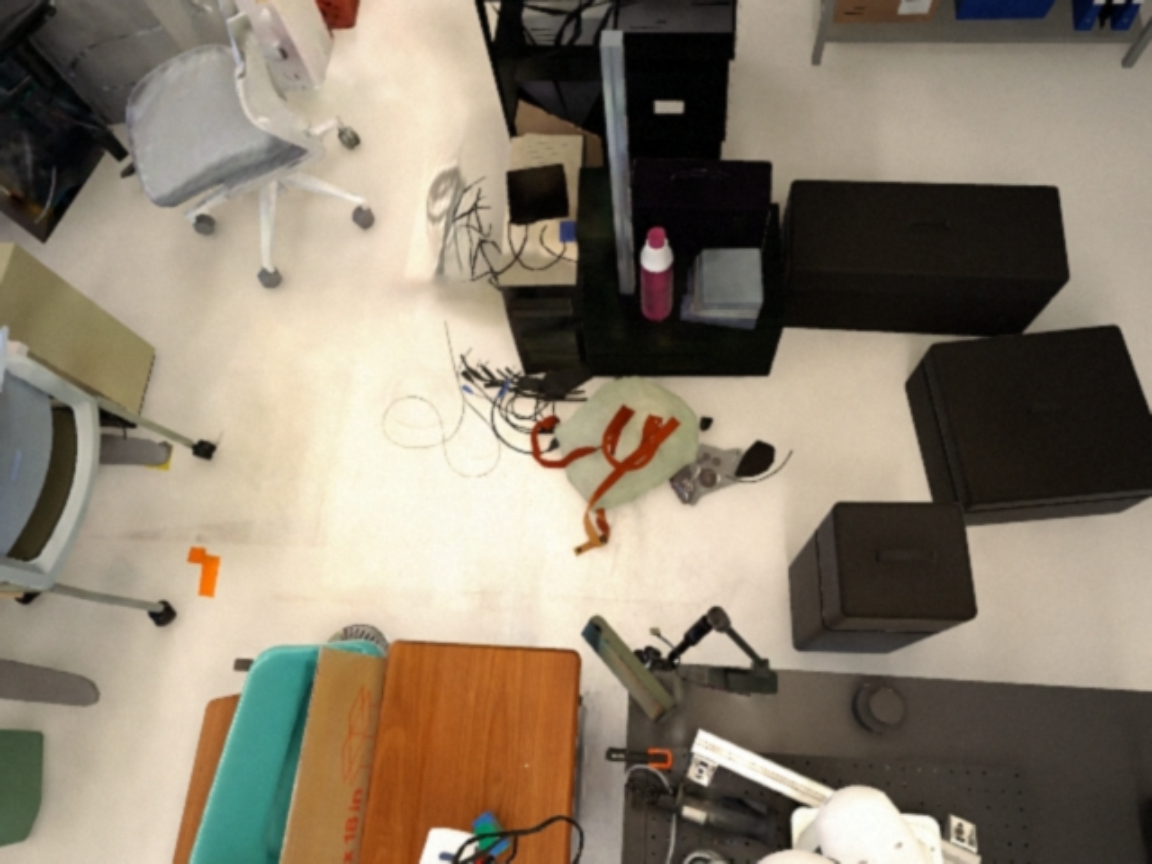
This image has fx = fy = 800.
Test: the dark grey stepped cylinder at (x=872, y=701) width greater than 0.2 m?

nope

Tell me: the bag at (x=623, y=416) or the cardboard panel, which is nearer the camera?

the cardboard panel

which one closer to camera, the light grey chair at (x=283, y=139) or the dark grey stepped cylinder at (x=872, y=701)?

the dark grey stepped cylinder

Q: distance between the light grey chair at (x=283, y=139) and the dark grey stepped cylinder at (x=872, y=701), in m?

1.99 m

